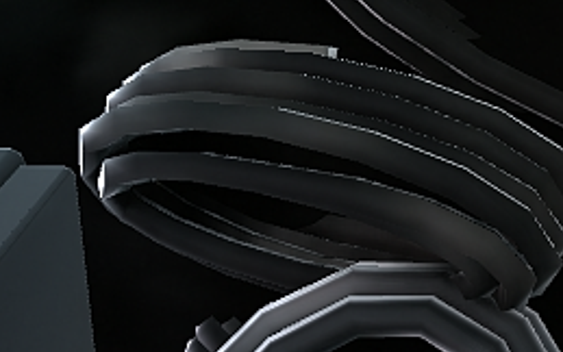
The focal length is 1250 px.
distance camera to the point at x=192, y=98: 12.2 cm
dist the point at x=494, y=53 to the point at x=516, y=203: 3.1 cm
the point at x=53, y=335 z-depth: 7.2 cm
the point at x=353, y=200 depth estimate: 11.0 cm
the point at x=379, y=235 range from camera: 12.9 cm
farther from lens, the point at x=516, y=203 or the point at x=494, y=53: The point at x=494, y=53
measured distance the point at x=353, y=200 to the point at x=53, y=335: 4.3 cm
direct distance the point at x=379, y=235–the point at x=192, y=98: 2.4 cm
